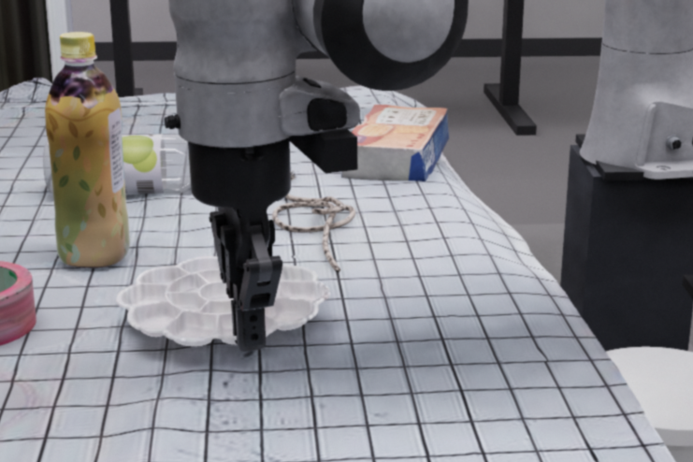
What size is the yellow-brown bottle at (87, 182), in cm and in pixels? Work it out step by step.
Actual span ≈ 19.6 cm
Edges: (79, 58), (93, 268)
Apparent span = √((93 − 79)² + (268 − 58)²) = 210 px
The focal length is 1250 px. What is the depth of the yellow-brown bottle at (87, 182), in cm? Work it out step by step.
Depth = focal length × actual span ÷ apparent span = 1250 × 19.6 ÷ 210 = 116.7 cm
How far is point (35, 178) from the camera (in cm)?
146.5
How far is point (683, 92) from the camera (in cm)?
148.4
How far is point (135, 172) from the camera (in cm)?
137.4
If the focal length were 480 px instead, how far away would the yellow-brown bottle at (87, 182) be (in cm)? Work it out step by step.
Depth = focal length × actual span ÷ apparent span = 480 × 19.6 ÷ 210 = 44.8 cm
